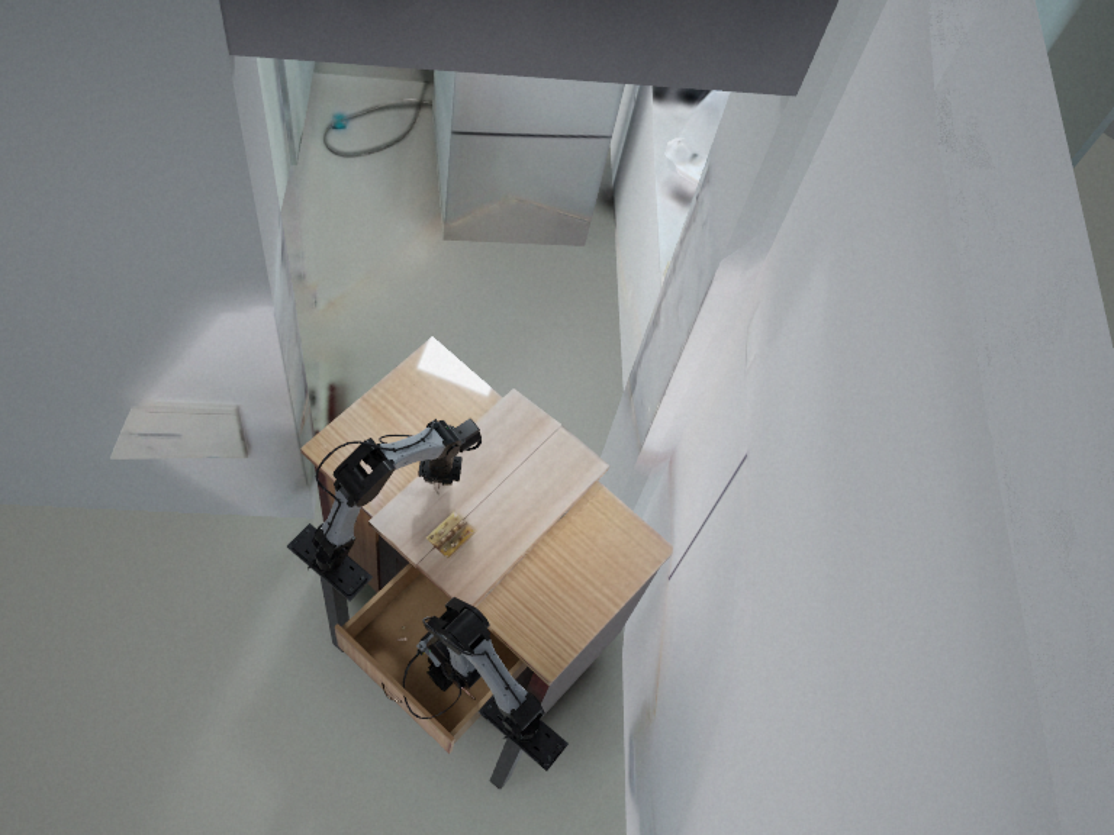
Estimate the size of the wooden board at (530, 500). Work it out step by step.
True size ≈ 54.3 cm
Edge pixels: (441, 591), (585, 446)
Apparent size = √((585 - 441)² + (591 - 446)²) = 204 px
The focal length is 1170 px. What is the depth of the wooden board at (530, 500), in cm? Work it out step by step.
Depth = focal length · true size / apparent size = 1170 · 54.3 / 204 = 311.4 cm
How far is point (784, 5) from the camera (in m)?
1.744
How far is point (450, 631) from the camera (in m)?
2.497
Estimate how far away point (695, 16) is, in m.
1.762
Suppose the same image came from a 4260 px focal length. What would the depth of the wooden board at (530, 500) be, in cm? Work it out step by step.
Depth = focal length · true size / apparent size = 4260 · 54.3 / 204 = 1133.9 cm
